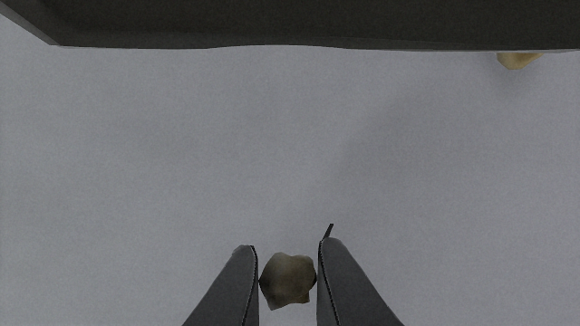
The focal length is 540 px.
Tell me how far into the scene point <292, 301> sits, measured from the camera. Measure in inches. 4.2 inches.
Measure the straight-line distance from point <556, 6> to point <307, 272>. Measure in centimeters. 9.1 centimeters.
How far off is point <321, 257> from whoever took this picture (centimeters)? 9.7 centimeters.
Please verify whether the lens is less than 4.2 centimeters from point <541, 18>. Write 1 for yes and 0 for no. 1
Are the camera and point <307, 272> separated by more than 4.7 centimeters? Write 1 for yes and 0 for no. 1
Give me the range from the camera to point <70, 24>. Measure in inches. 0.7 inches.
